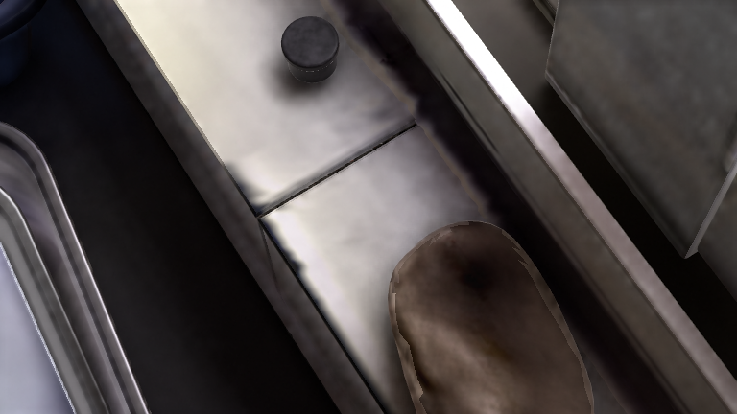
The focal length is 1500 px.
1. quick q: point (x=305, y=124) under 6in from the cam?
No.
2. For this image, determine the depth of the small black cylinder seen at (x=315, y=60).
13.3in.
3. Is it point (x=133, y=356) or point (x=516, y=157) that's farther from the camera?
Point (x=133, y=356).
4. Where along the depth axis is point (x=490, y=270), counting from the camera?
12.2in.
5. Estimate depth: point (x=547, y=68).
12.2in.
6. Judge whether point (x=417, y=308) lies more than 20in away from the camera.
No.
